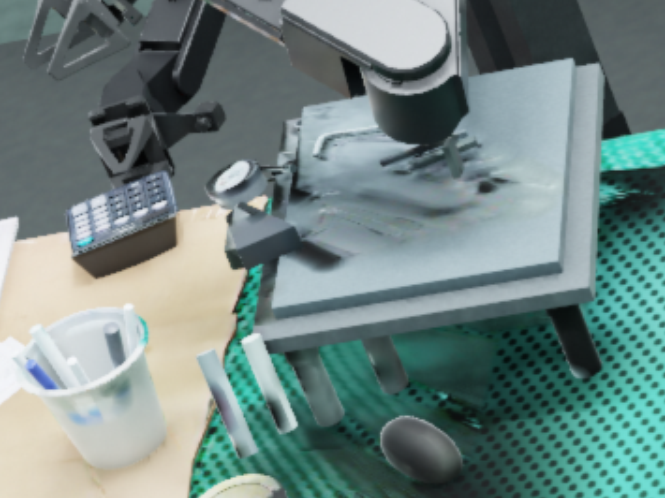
I want to know how far the raised platform at pixel <403, 251> is from the surface at <178, 135>.
64 cm

quick q: the surface at <178, 135> under 200 cm from the cam?
no

please estimate depth for the raised platform at pixel <403, 251>
393 cm

depth from camera for the surface at <163, 472>
401 cm

depth from camera for the surface at <255, 459>
399 cm

Estimate how far from the lens the surface at <163, 281> is.
427 cm

Length of the straight line joining the surface at <135, 276> and the surface at <163, 281>?
4 cm

